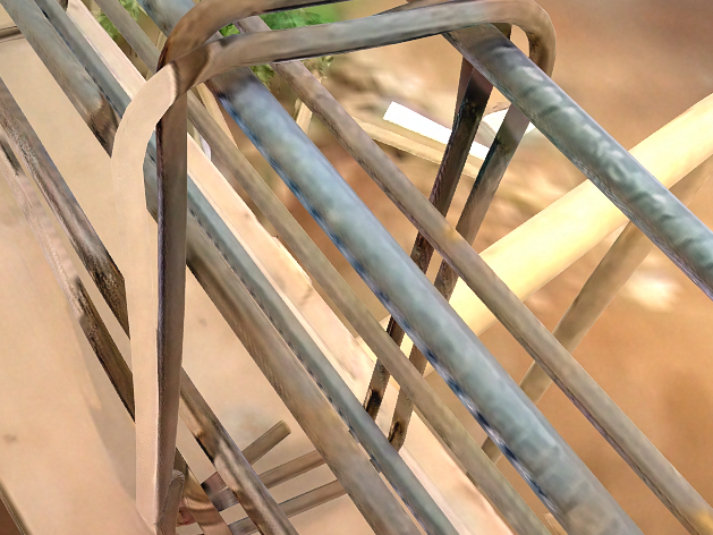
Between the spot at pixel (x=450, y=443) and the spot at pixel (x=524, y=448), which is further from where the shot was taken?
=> The spot at pixel (x=450, y=443)
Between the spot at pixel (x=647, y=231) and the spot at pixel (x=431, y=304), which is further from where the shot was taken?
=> The spot at pixel (x=647, y=231)
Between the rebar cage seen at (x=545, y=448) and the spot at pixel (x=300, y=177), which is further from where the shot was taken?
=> The spot at pixel (x=300, y=177)
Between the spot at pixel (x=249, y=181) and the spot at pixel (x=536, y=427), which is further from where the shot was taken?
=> The spot at pixel (x=249, y=181)
